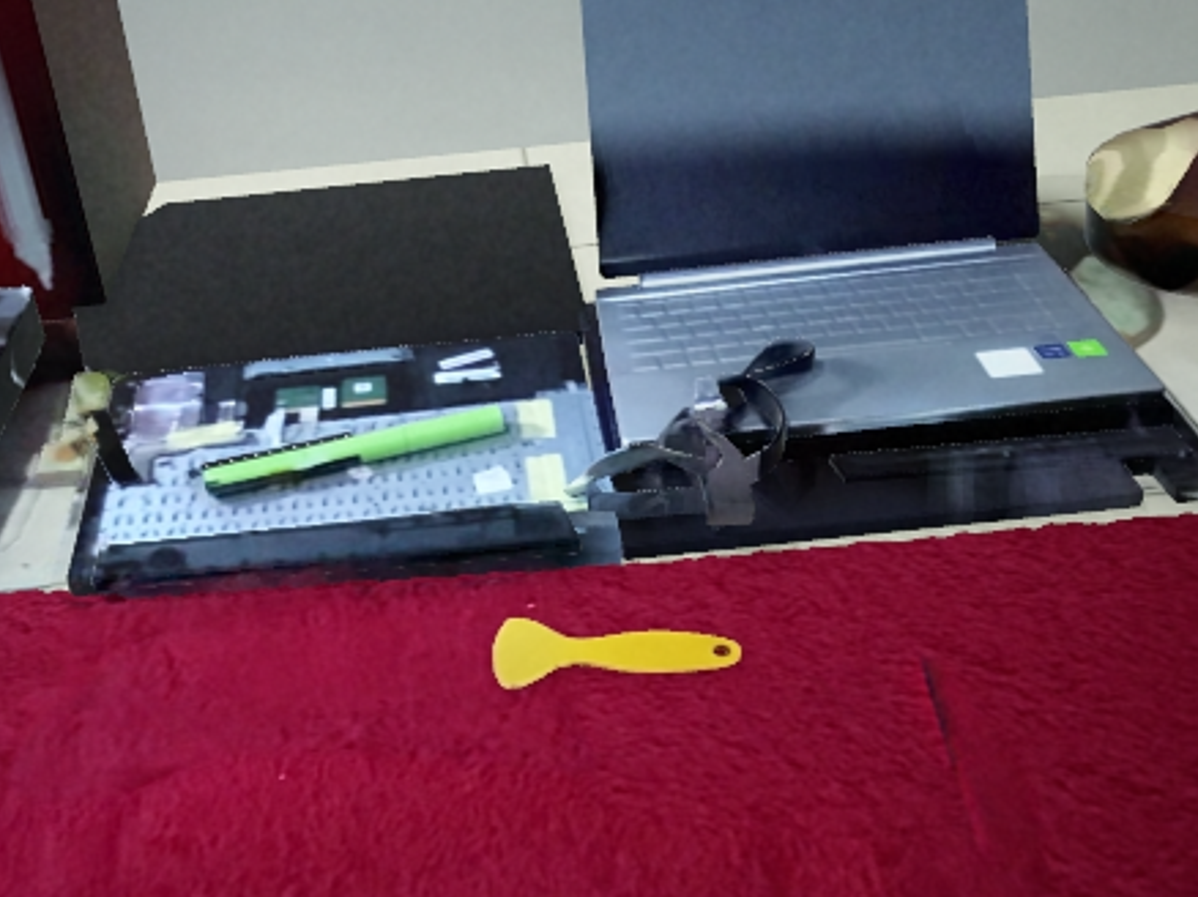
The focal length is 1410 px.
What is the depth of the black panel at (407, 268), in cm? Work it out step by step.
Physical size ≈ 37.8 cm
Edge pixels: (109, 296), (571, 253)
Apparent size = √((571 − 109)² + (296 − 253)²) = 464 px
Depth = focal length × physical size ÷ apparent size = 1410 × 37.8 ÷ 464 = 114.9 cm
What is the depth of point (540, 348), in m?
1.006
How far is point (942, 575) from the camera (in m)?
0.778
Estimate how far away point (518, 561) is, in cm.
81.5
